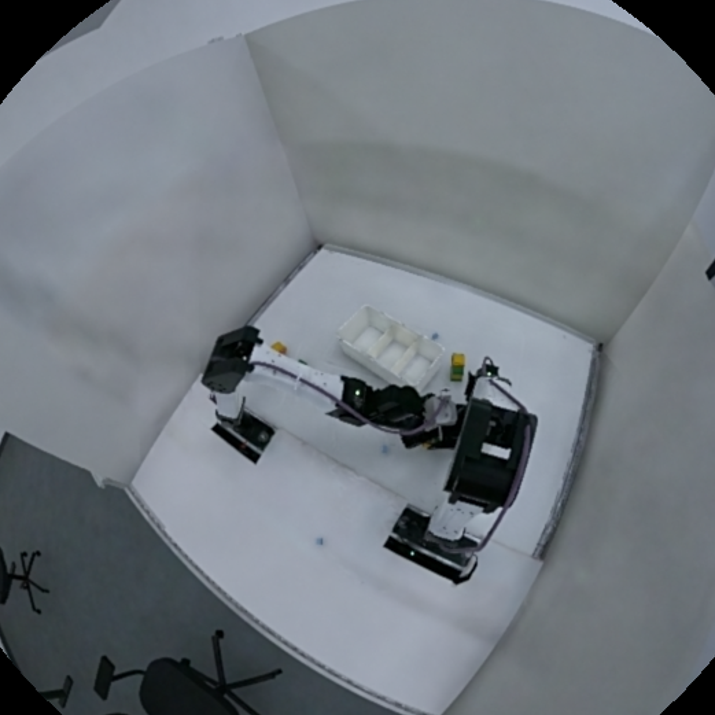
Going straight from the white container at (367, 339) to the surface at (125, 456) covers 88.9 centimetres.
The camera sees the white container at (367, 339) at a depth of 96.7 centimetres.
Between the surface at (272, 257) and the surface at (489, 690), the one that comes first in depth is the surface at (489, 690).
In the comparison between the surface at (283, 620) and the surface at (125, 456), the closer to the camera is the surface at (283, 620).
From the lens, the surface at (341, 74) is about 61.3 centimetres away.
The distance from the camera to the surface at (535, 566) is 54.4 centimetres.
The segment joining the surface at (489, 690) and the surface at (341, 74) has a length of 151.5 centimetres.
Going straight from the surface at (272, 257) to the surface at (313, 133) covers 49.6 centimetres.
